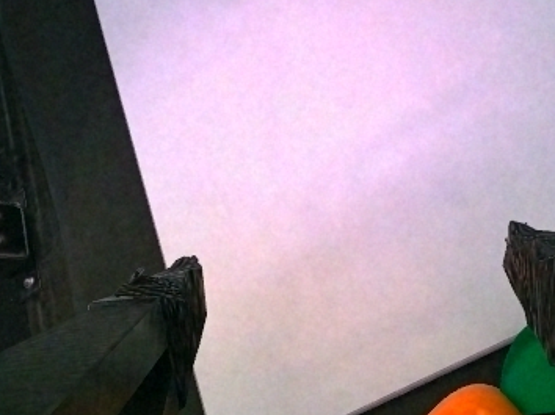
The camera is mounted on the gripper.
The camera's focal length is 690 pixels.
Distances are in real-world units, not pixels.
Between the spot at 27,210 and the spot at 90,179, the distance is 6 cm.
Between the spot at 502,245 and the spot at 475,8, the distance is 12 cm.
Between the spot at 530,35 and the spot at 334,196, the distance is 13 cm.
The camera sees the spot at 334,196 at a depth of 36 cm.
